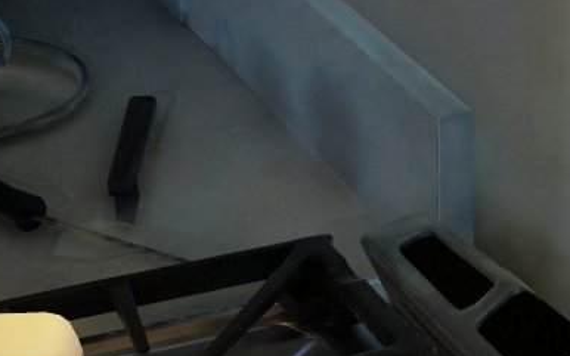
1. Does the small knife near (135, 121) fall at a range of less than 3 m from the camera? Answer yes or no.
Yes.
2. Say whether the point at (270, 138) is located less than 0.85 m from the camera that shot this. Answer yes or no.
No.
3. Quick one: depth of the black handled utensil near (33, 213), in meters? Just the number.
1.56
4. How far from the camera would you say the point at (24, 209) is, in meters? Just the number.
1.56
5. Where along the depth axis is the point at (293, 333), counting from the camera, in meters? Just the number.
1.45
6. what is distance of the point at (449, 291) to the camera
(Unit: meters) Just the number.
1.36
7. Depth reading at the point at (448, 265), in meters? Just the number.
1.38
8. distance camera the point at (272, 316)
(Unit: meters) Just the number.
1.45
